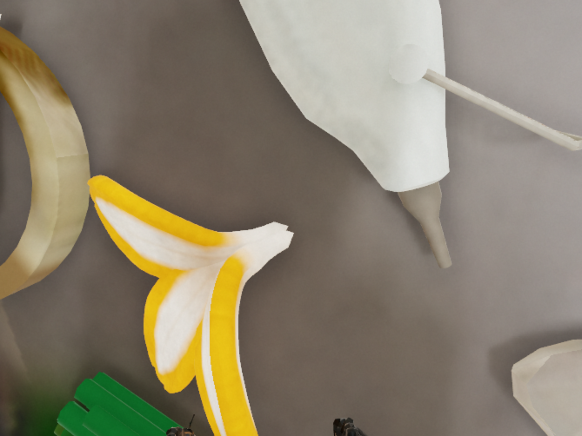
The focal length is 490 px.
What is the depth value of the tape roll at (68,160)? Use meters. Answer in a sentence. The camera is separated from the tape roll at (68,160) by 0.112 m.
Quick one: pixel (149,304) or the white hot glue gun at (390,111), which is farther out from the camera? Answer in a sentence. Comparing the white hot glue gun at (390,111) with pixel (149,304), the object at greater depth is pixel (149,304).
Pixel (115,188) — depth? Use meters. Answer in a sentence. In camera coordinates, pixel (115,188) has a depth of 0.102 m.
